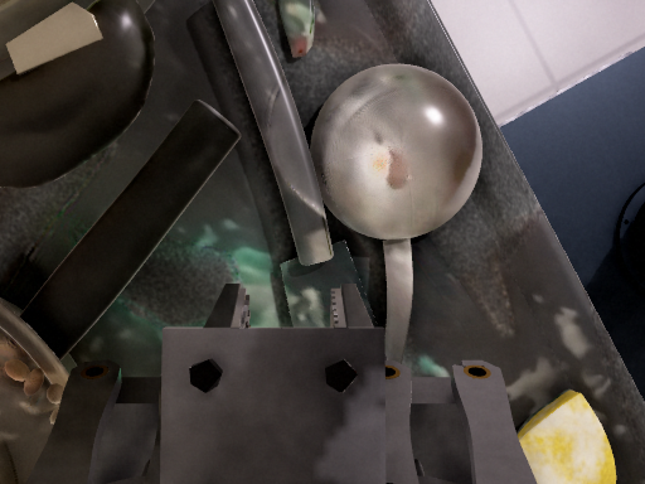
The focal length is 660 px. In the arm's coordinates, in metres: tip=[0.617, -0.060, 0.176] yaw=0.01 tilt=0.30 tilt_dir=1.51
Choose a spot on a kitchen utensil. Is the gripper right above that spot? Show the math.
Kitchen utensil: at (205, 150)
Where the gripper would land: (288, 281)
Gap right in the image ≈ -0.035 m
Gap up in the image ≈ 0.060 m
Image right, in the arm's axes = (cos(yaw), sin(yaw)) = (cos(0.01), sin(0.01)) = (1.000, 0.010)
Image up, in the arm's axes = (-sin(yaw), cos(yaw)) = (-0.010, 1.000)
Move = gap right · image right + gap up · image up = -0.035 · (1.000, 0.010) + 0.060 · (-0.010, 1.000) = (-0.036, 0.060) m
New position = tip + move = (0.617, -0.060) + (-0.036, 0.060) = (0.581, 0.000) m
Length of the move = √((-0.036)² + 0.060²) = 0.070 m
Lined up (within 0.02 m)? 0.070 ≥ 0.02, so no
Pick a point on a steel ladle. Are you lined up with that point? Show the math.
Steel ladle: at (369, 163)
Where the gripper would land: (288, 281)
Gap right in the image ≈ 0.038 m
Gap up in the image ≈ 0.059 m
Image right, in the arm's axes = (cos(yaw), sin(yaw)) = (cos(0.01), sin(0.01)) = (1.000, 0.010)
Image up, in the arm's axes = (-sin(yaw), cos(yaw)) = (-0.010, 1.000)
Move = gap right · image right + gap up · image up = 0.038 · (1.000, 0.010) + 0.059 · (-0.010, 1.000) = (0.037, 0.059) m
New position = tip + move = (0.617, -0.060) + (0.037, 0.059) = (0.654, -0.001) m
Length of the move = √(0.037² + 0.059²) = 0.070 m
Lined up (within 0.02 m)? 0.070 ≥ 0.02, so no
